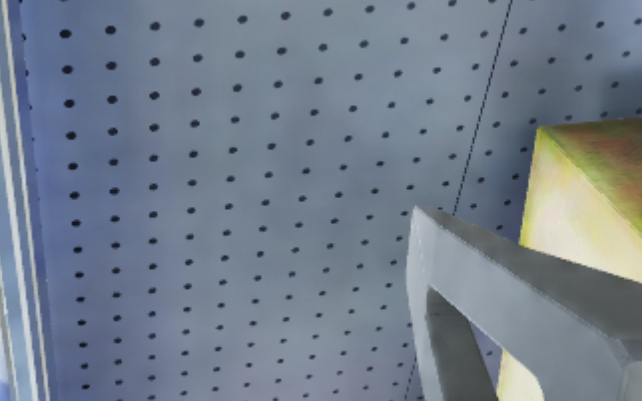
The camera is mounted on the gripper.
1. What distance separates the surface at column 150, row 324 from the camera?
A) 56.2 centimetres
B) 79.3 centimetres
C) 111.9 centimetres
B
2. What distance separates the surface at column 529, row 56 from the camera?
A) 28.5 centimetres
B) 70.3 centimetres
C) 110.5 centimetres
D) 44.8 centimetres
B
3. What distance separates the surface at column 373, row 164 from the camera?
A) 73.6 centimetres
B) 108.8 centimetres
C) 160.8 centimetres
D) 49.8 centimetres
A
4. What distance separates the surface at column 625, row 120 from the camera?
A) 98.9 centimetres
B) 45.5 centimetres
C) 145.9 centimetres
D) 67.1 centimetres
D
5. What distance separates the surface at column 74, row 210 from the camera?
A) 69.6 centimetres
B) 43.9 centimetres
A
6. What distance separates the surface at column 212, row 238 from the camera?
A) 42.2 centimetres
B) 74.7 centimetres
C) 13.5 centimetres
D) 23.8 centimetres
B
